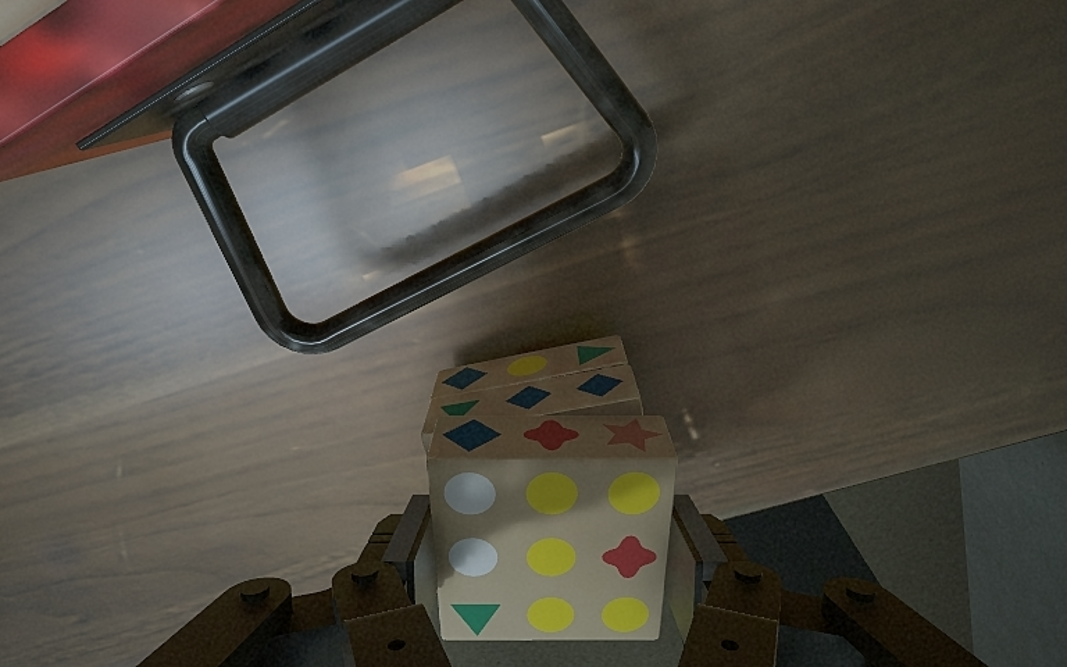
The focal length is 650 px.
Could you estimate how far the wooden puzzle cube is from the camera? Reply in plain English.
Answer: Looks like 15.0 cm.
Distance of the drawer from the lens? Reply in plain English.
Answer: I'd estimate 9.8 cm.
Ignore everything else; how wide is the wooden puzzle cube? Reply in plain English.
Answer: It's about 5.6 cm across.
